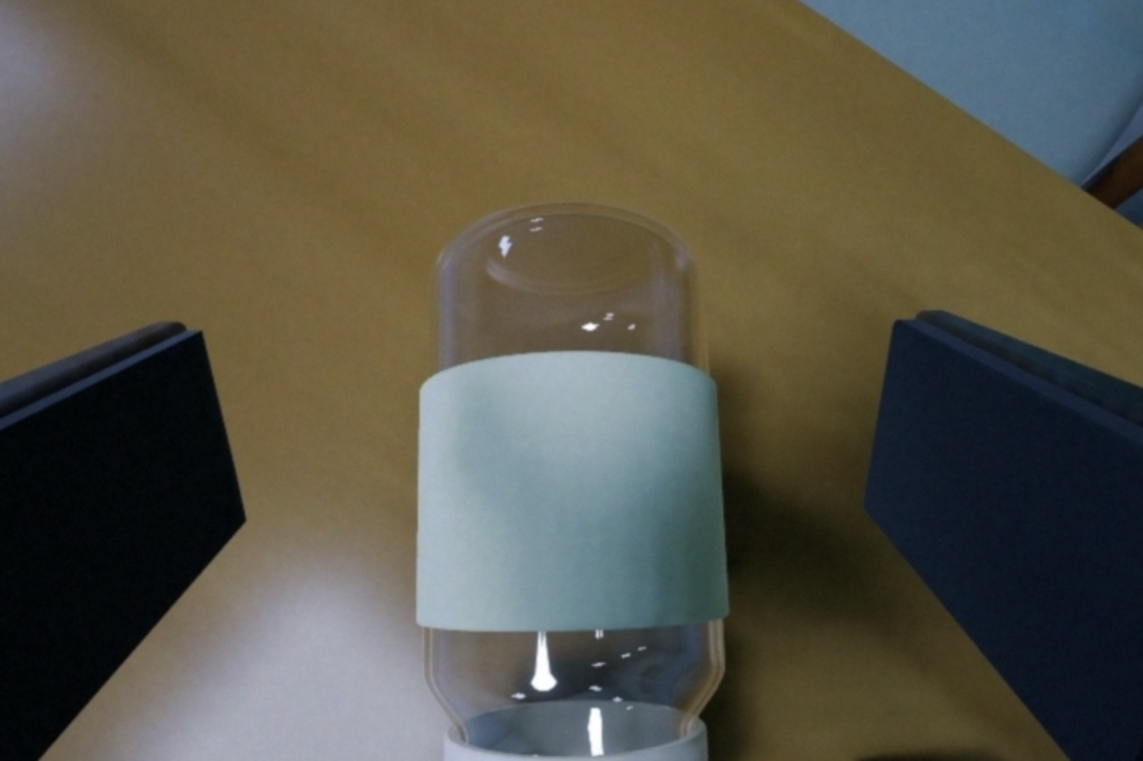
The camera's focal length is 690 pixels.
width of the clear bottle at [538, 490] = 73 mm
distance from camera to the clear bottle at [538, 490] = 148 mm
